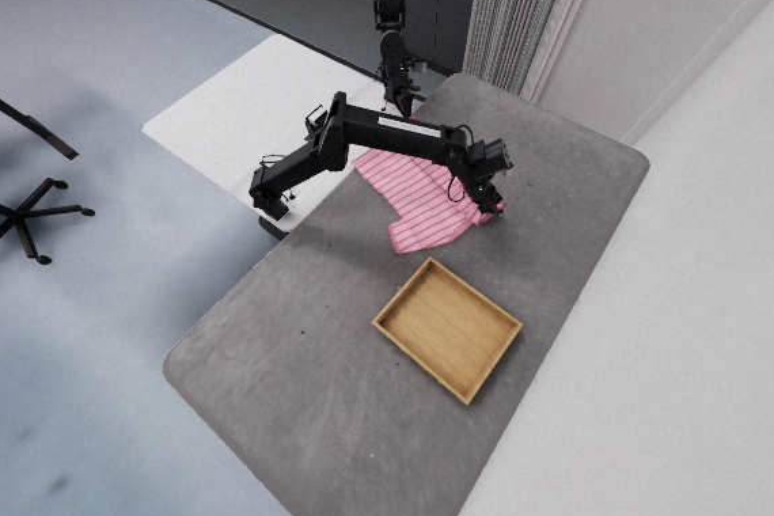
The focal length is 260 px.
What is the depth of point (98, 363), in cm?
136.9
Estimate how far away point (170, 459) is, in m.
1.214
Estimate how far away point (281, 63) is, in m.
1.005
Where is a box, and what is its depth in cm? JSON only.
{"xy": [427, 330], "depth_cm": 65.1}
